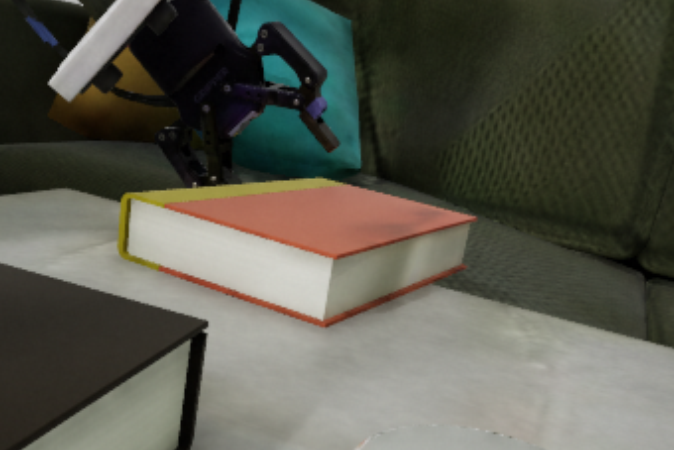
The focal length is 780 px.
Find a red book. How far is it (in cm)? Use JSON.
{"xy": [300, 246], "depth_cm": 42.9}
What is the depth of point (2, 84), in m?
0.996
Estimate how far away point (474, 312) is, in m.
0.521
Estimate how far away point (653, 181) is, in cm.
105.1
